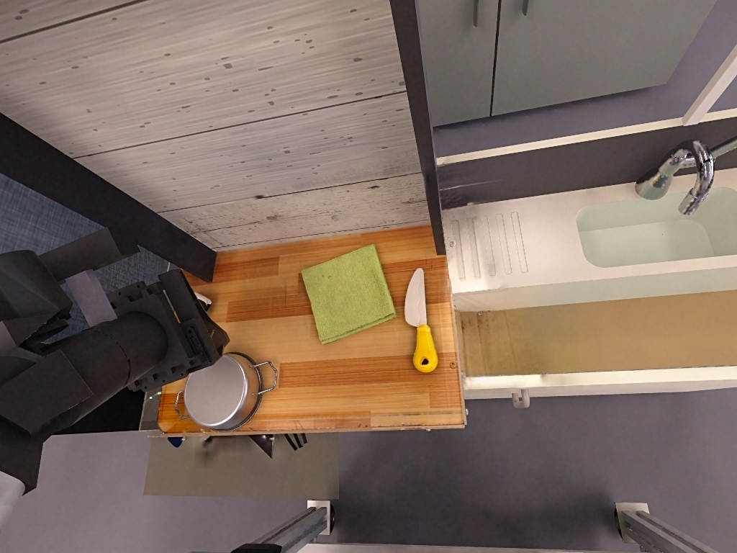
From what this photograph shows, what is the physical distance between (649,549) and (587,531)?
0.623 ft

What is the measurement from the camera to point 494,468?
0.852m

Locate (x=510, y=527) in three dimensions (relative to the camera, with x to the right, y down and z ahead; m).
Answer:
(0.298, 0.525, 0.811)

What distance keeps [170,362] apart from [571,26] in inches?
39.76

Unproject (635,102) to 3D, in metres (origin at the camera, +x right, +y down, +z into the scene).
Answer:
(0.726, -0.473, 1.053)

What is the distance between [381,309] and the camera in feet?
1.575

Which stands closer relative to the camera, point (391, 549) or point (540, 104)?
point (391, 549)

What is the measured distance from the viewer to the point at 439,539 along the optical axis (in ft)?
2.733

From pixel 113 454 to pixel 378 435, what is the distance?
0.756 m

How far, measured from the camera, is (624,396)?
0.839m

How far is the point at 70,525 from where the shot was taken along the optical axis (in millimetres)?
1039

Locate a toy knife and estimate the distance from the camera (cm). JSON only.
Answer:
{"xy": [417, 296], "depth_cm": 47.4}

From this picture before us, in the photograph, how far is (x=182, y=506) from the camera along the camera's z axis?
0.985m

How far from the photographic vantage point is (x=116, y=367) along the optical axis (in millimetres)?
291

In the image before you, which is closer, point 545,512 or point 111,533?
point 545,512

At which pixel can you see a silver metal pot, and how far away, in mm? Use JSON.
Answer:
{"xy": [208, 394], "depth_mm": 468}

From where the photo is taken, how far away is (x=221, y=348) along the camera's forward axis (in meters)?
0.421

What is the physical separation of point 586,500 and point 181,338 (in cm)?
85.8

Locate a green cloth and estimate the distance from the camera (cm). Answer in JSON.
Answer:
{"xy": [353, 291], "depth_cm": 49.7}

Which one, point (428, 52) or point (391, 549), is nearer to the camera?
point (391, 549)
